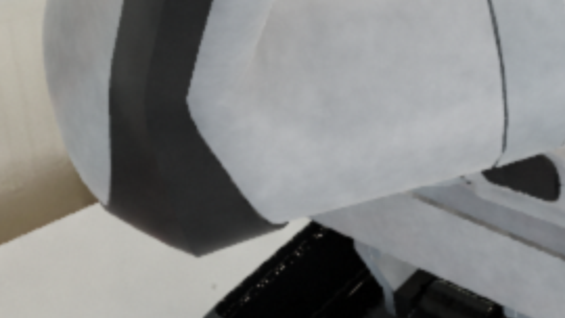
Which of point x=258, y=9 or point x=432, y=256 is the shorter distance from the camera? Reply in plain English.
Between point x=258, y=9 and point x=432, y=256, the one that comes first in depth is point x=258, y=9.
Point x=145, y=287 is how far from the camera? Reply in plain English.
The distance from the camera to point x=145, y=287 is 33.8 inches.
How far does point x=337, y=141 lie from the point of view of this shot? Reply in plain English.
The photo places point x=337, y=141 at a depth of 16.4 inches.
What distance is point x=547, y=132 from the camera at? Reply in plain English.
The camera sees point x=547, y=132 at a depth of 17.2 inches.
